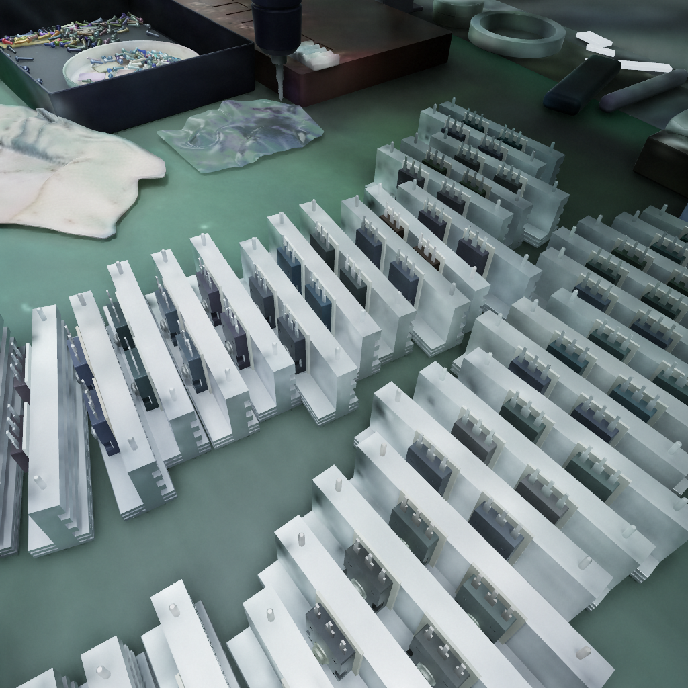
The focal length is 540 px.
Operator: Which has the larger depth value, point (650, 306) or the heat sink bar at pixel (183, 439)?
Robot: Point (650, 306) is farther.
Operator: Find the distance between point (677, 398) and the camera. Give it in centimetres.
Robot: Looks like 20.7 centimetres.
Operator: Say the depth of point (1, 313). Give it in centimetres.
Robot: About 25.7 centimetres from the camera.
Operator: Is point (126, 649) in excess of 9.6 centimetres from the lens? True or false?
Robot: True.
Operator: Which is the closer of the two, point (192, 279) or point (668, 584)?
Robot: Point (668, 584), by the look of it.
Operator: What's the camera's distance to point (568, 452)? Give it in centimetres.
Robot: 19.1 centimetres, roughly.
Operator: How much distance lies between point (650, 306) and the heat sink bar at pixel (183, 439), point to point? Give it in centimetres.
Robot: Best guess: 20.4 centimetres.
